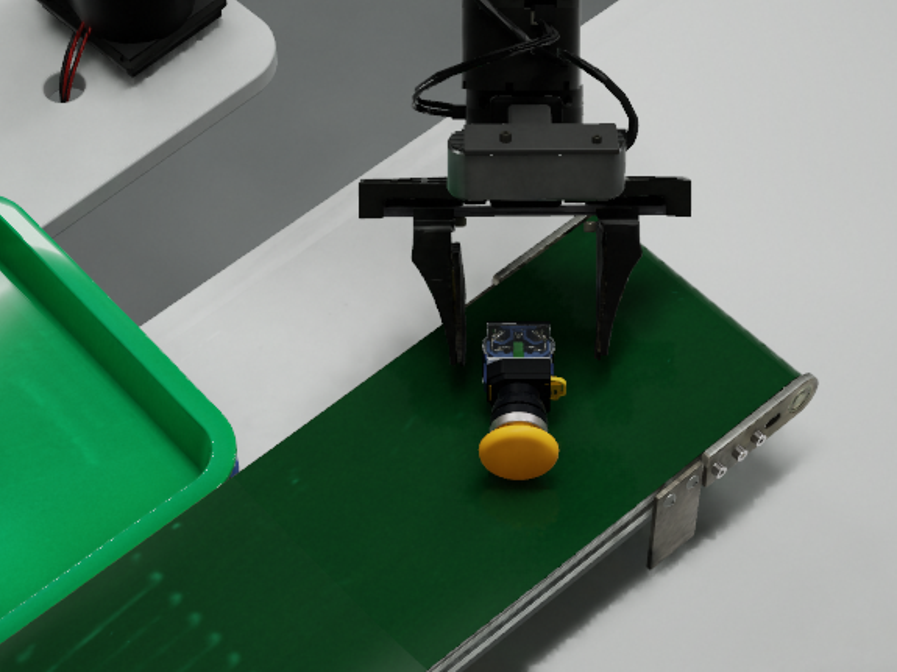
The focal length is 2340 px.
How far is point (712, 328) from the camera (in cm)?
117.6
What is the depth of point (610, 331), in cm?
113.3
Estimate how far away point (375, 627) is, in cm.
108.2
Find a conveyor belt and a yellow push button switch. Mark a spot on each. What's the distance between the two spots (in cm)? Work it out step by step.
Conveyor belt: pixel (670, 498), depth ≈ 112.5 cm
Yellow push button switch: pixel (510, 454), depth ≈ 110.5 cm
Difference across the image ≈ 8.1 cm
Depth difference = 112.5 − 110.5 = 2.0 cm
Distance = √(difference across the image² + depth difference²) = √(8.1² + 2.0²) = 8.3 cm
